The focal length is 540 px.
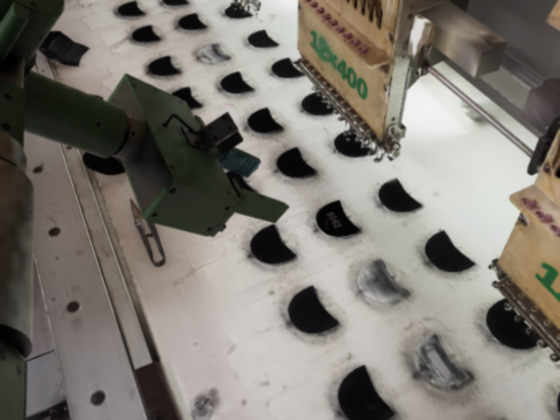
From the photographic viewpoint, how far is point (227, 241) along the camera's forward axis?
61.9cm

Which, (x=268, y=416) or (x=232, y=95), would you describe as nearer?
(x=268, y=416)

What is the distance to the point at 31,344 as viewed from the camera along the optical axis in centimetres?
23.5

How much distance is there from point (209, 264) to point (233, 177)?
0.135 m

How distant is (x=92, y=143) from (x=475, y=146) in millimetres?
503

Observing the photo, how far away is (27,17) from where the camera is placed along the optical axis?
30.5cm

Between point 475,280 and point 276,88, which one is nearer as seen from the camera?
point 475,280

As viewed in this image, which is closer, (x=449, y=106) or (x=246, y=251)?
(x=246, y=251)

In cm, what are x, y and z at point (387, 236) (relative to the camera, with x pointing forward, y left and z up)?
(61.9, -12.2, -3.0)

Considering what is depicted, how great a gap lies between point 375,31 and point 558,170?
0.771 ft

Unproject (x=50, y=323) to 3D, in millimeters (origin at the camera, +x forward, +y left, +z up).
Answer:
(539, 228, -112)

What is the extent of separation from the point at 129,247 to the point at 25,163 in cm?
33.0

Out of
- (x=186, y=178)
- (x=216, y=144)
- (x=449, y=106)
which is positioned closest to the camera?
(x=186, y=178)

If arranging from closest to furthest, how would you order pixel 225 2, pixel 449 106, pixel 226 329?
pixel 226 329
pixel 449 106
pixel 225 2

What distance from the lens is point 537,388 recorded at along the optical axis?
1.630ft

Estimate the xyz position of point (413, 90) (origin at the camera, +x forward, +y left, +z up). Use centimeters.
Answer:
(80.1, -19.7, 17.6)

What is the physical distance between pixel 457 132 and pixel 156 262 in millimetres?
434

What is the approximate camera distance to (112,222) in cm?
64.1

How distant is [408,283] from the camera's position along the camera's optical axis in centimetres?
57.5

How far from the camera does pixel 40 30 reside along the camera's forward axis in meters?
0.329

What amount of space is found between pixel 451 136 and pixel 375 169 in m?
0.125

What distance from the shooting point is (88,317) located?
543 mm

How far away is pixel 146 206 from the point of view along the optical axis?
421 millimetres
